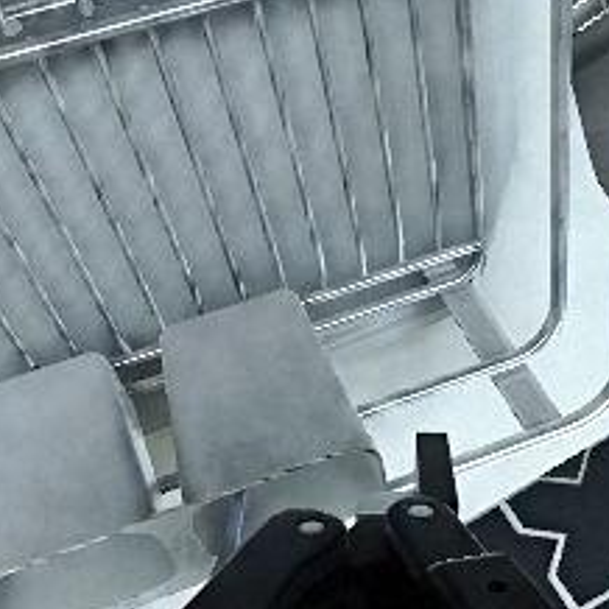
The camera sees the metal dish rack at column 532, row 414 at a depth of 29 cm.
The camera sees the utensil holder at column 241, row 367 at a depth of 28 cm.
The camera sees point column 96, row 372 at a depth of 30 cm.
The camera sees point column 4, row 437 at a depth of 28 cm.
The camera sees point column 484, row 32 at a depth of 33 cm.
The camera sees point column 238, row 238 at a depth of 34 cm.
